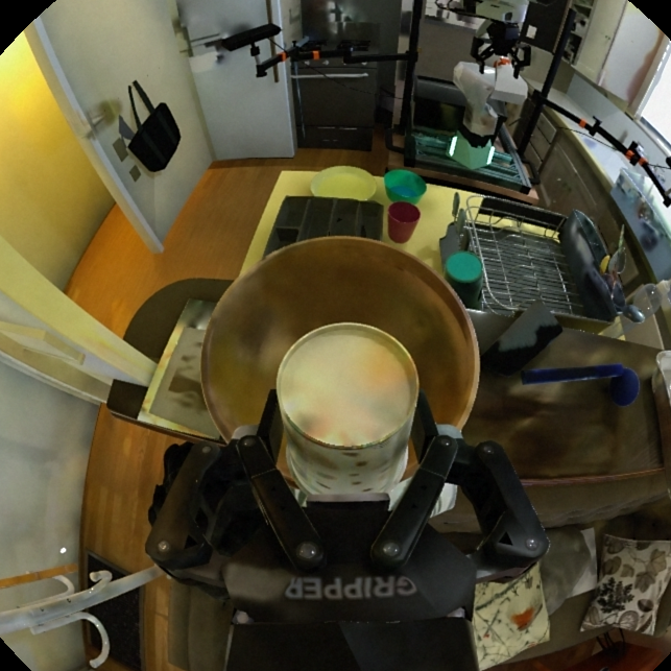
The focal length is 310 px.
Which one is more distant from the lens: the dark rectangular block at pixel [510, 361] or the clear soap dispenser bottle at pixel [647, 294]?
Answer: The clear soap dispenser bottle
What is the depth value of the white coat rack at pixel [99, 594] (cm)?
Answer: 36.8 centimeters
From the camera's point of view, is the paper cup at pixel [337, 382] more than 5 centimeters away? Yes or no?
Answer: Yes
